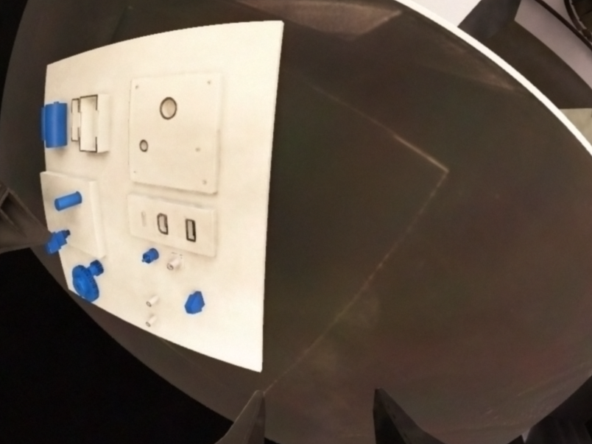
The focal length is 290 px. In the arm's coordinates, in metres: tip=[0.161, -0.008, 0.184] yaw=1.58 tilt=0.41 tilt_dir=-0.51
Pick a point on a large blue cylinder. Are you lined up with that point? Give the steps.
Large blue cylinder: at (60, 113)
Spot straight below the gripper: (352, 234)
Error right in the picture ~ -0.361 m
Error up in the picture ~ 0.135 m
Picture right, in the arm's axes = (cos(yaw), sin(yaw)) = (cos(1.58), sin(1.58)) = (-0.009, 1.000)
Picture up, in the arm's axes = (-sin(yaw), cos(yaw)) = (-1.000, -0.009)
Move = error right * picture right + error up * picture up = -0.361 * (-0.009, 1.000) + 0.135 * (-1.000, -0.009) = (-0.132, -0.362) m
Target = tip + move = (0.161, -0.008) + (-0.132, -0.362) = (0.029, -0.370) m
Length of the move = sqrt((-0.132)**2 + (-0.362)**2) = 0.385 m
Lined up (within 0.02 m)? 0.385 >= 0.02, so no
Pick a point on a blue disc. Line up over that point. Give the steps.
Blue disc: at (83, 280)
Spot straight below the gripper: (352, 234)
Error right in the picture ~ -0.386 m
Error up in the picture ~ -0.112 m
Picture right, in the arm's axes = (cos(yaw), sin(yaw)) = (cos(1.58), sin(1.58)) = (-0.009, 1.000)
Picture up, in the arm's axes = (-sin(yaw), cos(yaw)) = (-1.000, -0.009)
Move = error right * picture right + error up * picture up = -0.386 * (-0.009, 1.000) + (-0.112) * (-1.000, -0.009) = (0.115, -0.385) m
Target = tip + move = (0.161, -0.008) + (0.115, -0.385) = (0.276, -0.393) m
Length of the move = sqrt(0.115**2 + (-0.385)**2) = 0.402 m
Lined up to begin with (within 0.02 m)? 0.402 >= 0.02, so no
